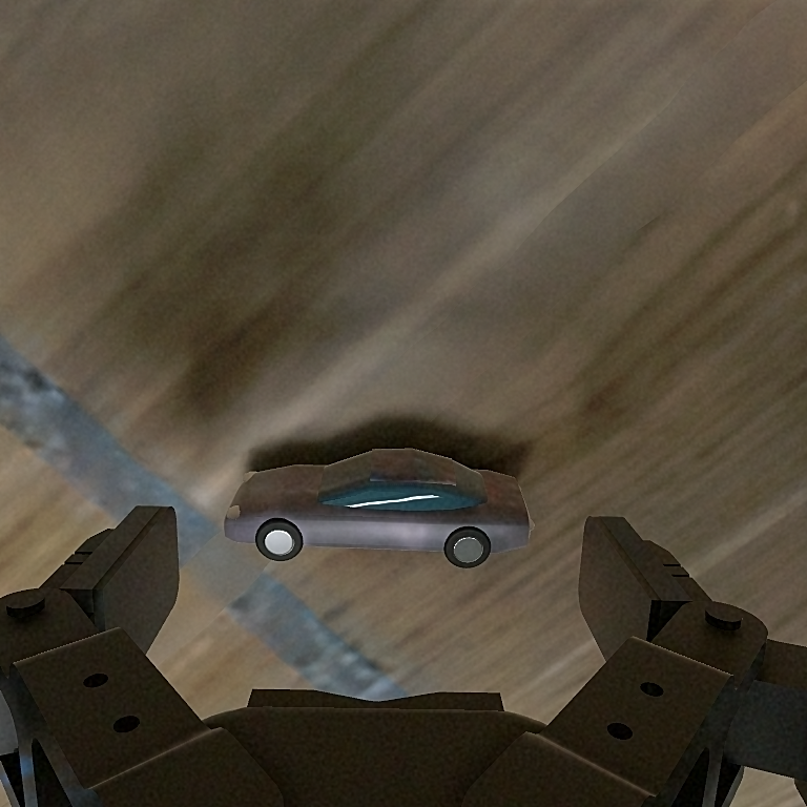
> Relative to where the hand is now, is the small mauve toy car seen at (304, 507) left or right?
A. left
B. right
A
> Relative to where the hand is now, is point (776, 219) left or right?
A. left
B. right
B
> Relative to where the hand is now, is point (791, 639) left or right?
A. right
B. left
A
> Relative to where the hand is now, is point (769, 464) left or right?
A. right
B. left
A
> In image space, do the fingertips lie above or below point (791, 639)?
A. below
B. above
B
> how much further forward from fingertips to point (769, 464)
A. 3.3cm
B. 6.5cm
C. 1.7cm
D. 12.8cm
A
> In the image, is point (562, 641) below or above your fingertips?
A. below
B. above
A
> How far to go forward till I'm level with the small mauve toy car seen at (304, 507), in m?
0.008m
